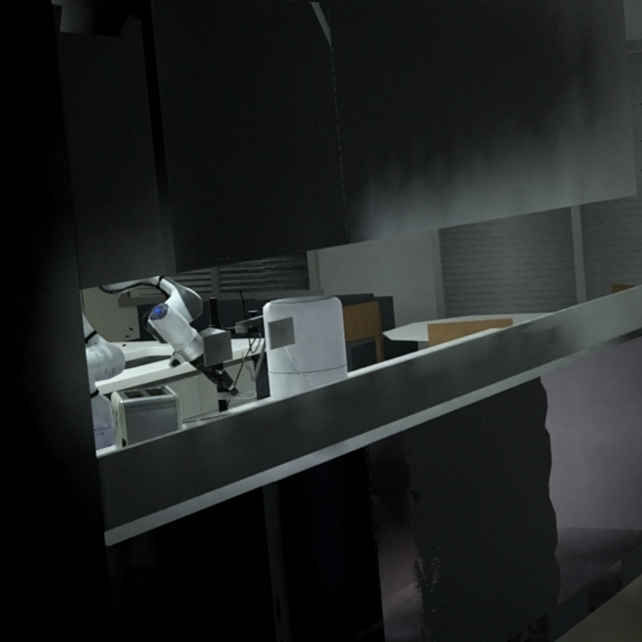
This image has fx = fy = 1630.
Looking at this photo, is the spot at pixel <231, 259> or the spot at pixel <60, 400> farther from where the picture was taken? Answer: the spot at pixel <231, 259>
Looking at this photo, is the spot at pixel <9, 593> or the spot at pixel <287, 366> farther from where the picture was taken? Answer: the spot at pixel <287, 366>
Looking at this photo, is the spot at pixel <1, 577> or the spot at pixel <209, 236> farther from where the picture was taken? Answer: the spot at pixel <209, 236>
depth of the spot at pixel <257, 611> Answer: 4.04 meters
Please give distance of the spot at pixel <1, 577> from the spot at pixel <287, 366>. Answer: 1.42 meters
